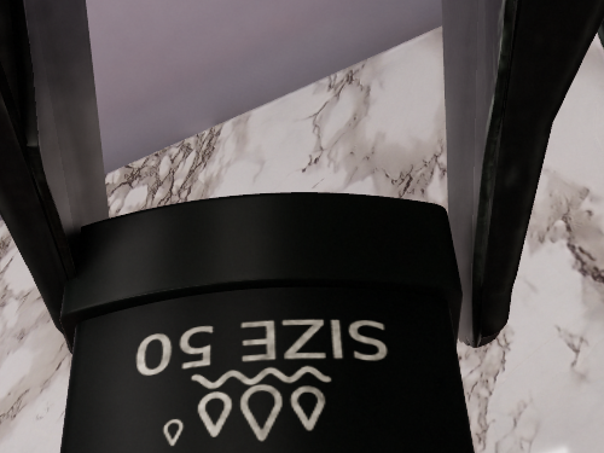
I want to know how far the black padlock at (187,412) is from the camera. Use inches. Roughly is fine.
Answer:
About 5 in.
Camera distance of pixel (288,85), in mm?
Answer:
Looks like 768 mm.
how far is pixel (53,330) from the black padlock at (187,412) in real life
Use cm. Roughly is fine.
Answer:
Straight line: 56 cm.
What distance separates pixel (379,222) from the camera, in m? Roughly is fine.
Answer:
0.14 m, roughly.
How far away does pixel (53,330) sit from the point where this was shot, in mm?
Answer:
Looks like 663 mm.
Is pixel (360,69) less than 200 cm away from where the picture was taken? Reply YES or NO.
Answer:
YES
